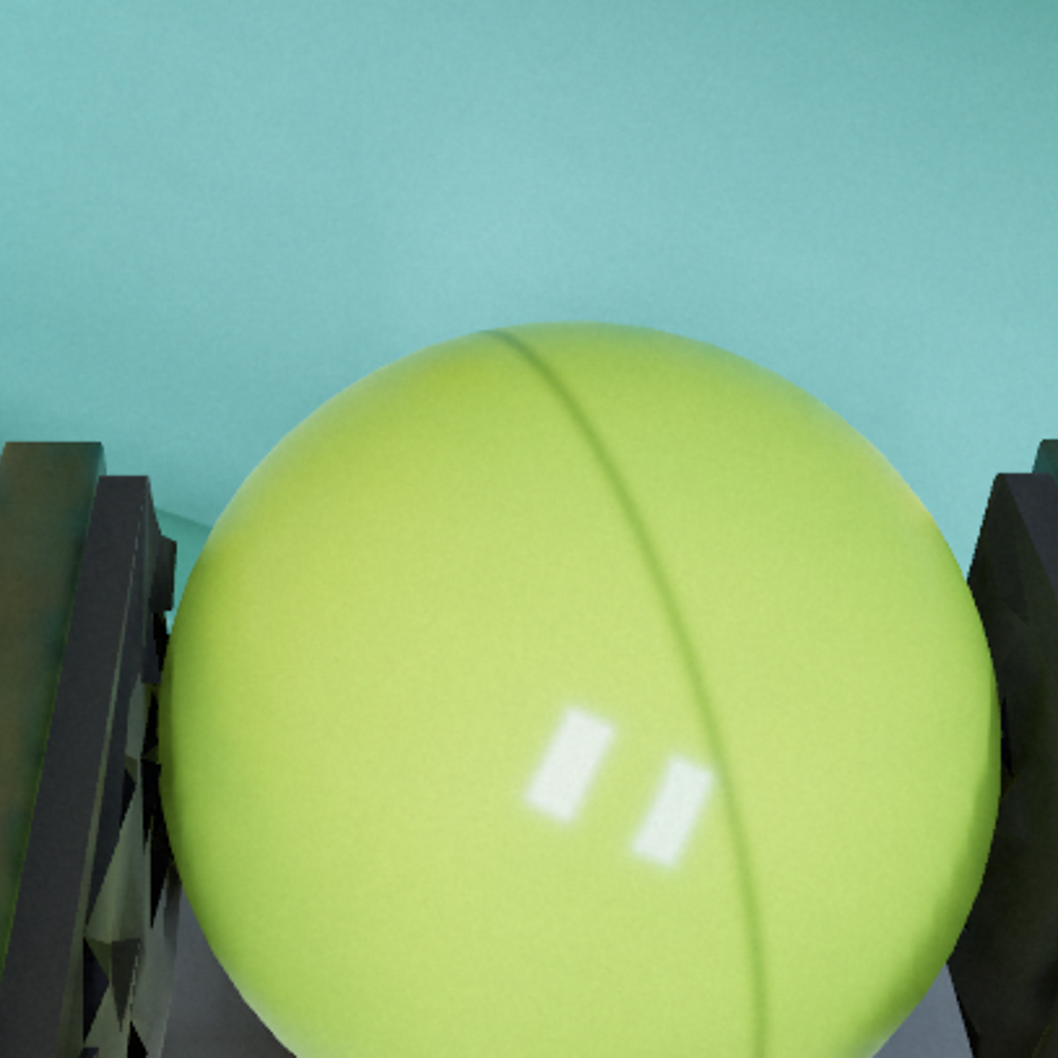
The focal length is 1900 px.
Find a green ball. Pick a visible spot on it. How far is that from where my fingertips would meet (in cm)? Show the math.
Where the fingertips would meet: pixel (557, 657), depth ≈ 8.5 cm
Green ball: pixel (661, 799), depth ≈ 6.2 cm
Ahead = object depth - fingertip depth = 6.2 - 8.5 = -2.3 cm
Right of the fingertips ≈ 0.1 cm
Down from the fingertips ≈ 0.2 cm
Total distance = sqrt(ahead^2 + right^2 + down^2) = sqrt((-2.3)^2 + 0.1^2 + 0.2^2) = 2.3 cm
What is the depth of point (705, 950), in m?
0.063
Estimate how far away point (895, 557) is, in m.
0.068
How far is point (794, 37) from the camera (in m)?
0.175
